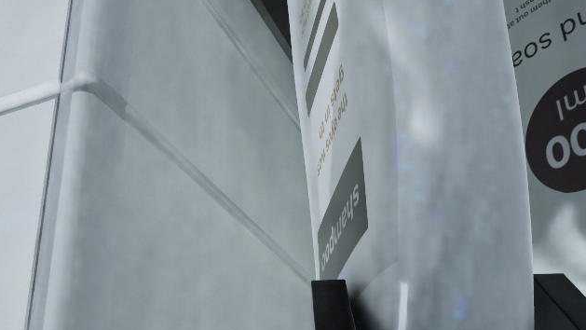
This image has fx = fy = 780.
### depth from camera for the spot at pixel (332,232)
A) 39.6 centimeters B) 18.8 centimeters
B

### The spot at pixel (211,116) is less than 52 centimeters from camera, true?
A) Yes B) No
A

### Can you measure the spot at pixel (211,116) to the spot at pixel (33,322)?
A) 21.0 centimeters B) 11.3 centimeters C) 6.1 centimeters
B

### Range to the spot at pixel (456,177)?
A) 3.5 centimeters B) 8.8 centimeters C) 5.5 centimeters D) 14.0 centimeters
D

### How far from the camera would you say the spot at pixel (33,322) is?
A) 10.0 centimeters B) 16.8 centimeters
B

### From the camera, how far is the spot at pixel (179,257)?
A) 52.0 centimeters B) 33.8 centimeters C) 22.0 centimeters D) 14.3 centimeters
C

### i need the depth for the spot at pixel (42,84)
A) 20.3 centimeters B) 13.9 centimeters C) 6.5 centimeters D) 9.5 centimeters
A

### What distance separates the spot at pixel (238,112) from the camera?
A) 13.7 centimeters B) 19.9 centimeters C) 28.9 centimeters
C

